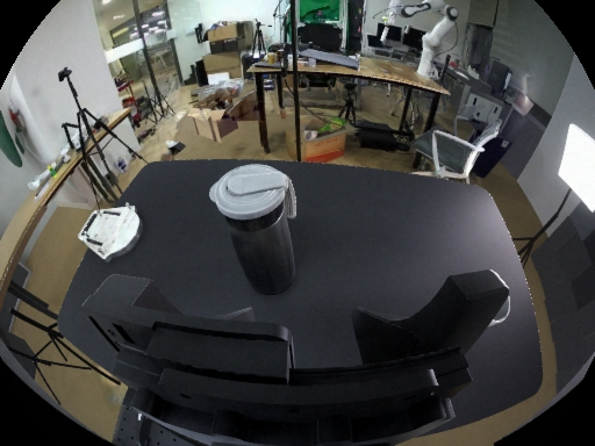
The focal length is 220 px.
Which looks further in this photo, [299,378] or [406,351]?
[406,351]

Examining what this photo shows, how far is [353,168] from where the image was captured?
644mm

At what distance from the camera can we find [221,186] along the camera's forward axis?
256 mm

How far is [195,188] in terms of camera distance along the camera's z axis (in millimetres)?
607

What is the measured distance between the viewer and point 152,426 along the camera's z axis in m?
0.23

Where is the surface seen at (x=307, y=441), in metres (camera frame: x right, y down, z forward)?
(0.002, 0.043, 0.029)

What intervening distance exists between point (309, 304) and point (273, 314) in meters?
0.07

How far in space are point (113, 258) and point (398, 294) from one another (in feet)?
2.29

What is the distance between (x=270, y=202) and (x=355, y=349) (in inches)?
11.55

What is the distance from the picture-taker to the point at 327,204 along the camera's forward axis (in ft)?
1.82

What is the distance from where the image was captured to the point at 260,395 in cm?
2.7

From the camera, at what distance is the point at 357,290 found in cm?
41.2

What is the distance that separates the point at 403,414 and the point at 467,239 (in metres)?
0.61

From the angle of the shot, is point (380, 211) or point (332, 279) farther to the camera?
point (380, 211)

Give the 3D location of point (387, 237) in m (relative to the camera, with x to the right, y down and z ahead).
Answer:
(0.207, 0.033, 0.488)

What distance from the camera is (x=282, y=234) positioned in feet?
0.98

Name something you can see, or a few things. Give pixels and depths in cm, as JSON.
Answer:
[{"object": "light grey lid", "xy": [253, 188], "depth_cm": 24.8}, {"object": "dark cylindrical container", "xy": [271, 241], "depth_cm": 28.7}]

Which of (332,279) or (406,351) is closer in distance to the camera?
(406,351)
